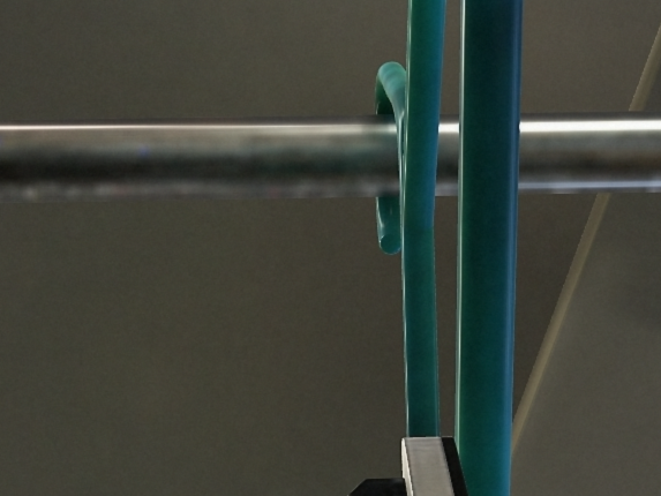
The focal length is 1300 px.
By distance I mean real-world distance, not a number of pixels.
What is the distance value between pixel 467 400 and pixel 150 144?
0.21 meters

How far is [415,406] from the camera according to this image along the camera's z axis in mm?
308

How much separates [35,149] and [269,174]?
0.07 meters

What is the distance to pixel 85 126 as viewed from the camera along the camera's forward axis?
15.57 inches

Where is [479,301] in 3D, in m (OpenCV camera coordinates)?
(0.022, 0.008, 0.196)

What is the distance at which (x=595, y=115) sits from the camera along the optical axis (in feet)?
1.31

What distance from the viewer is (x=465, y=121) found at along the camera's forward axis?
19.0 cm

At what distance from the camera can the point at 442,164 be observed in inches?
15.52

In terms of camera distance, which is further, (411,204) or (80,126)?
(80,126)

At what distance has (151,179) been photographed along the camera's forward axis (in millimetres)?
394

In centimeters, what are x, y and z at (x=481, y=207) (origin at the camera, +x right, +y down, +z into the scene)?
(2.2, -0.6, 19.2)

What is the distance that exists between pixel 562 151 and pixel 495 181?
0.21 m

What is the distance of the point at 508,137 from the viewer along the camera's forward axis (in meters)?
0.19

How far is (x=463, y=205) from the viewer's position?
0.19 meters

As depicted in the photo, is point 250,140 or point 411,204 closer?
point 411,204

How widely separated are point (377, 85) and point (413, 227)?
102mm

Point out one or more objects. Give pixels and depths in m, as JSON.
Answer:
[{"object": "teal hanger", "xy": [488, 82], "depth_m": 0.187}]
